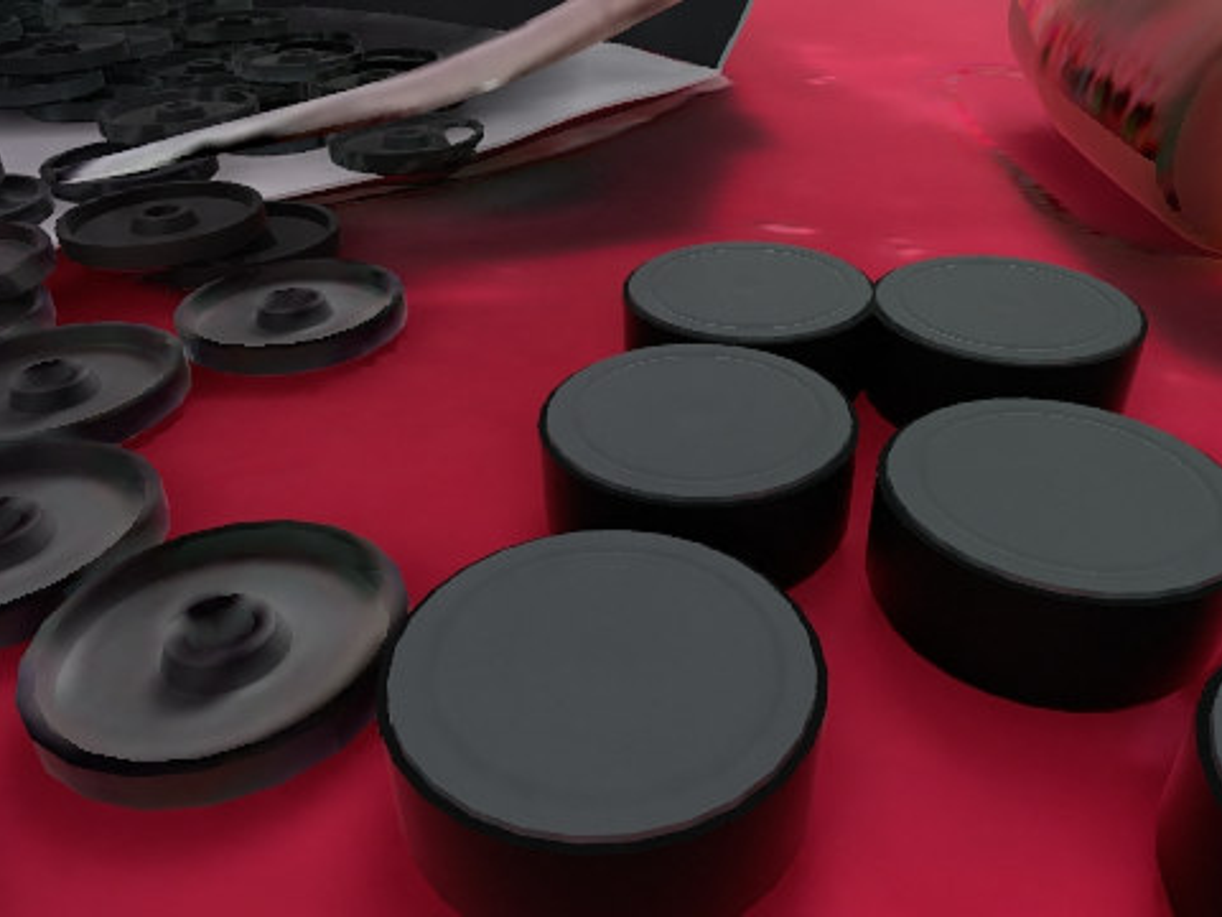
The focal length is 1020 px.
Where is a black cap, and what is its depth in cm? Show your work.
Location: (640, 719)
Endpoints: (376, 723), (824, 723)
Apparent size = 824 - 376 = 448 px
Actual size: about 3.3 cm
Distance = focal length * actual size / apparent size = 1020 * 3.3 / 448 = 7.5 cm
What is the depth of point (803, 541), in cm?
10.3
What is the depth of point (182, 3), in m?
0.37
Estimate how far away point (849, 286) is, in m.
0.14
